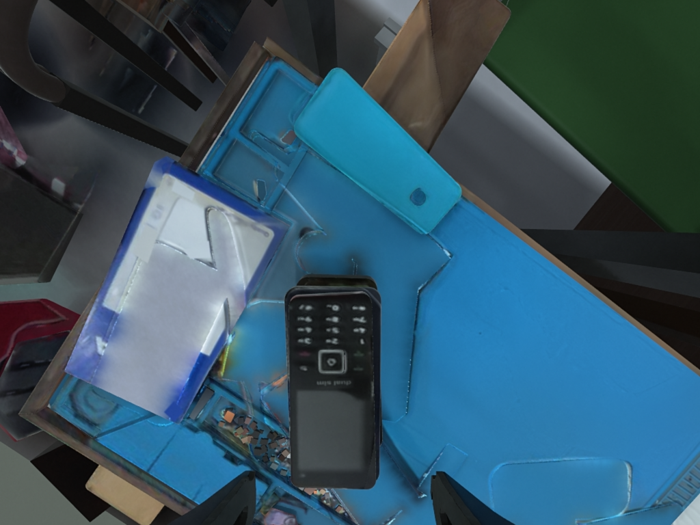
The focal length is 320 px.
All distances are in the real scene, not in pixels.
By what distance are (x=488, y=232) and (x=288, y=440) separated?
0.237 m

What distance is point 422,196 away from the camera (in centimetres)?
24.7

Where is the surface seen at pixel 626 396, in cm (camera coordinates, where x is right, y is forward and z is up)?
(23.3, 26.9, -11.3)

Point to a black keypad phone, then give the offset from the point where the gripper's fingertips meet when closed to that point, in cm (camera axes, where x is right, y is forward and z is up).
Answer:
[319,401], offset (-1.7, 6.8, 0.4)

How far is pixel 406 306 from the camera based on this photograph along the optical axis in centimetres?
25.7

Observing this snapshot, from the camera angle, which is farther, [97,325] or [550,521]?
[550,521]

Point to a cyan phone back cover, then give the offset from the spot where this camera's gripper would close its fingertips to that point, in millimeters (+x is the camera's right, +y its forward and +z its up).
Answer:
[359, 132], offset (10, 102, 186)

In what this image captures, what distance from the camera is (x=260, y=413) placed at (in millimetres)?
261

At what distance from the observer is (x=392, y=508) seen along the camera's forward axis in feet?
0.912

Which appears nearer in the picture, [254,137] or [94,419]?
[254,137]

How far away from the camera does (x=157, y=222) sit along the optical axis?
235 mm

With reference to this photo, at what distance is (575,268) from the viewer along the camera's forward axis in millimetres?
581

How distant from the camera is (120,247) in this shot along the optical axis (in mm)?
236

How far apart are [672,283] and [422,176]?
0.397 metres

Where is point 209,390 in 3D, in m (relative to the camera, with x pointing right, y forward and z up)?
(-0.113, 0.258, -0.104)

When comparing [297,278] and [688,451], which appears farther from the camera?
[688,451]

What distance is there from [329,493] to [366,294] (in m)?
0.200

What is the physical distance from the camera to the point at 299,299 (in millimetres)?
191

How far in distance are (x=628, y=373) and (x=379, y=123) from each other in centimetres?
28.9
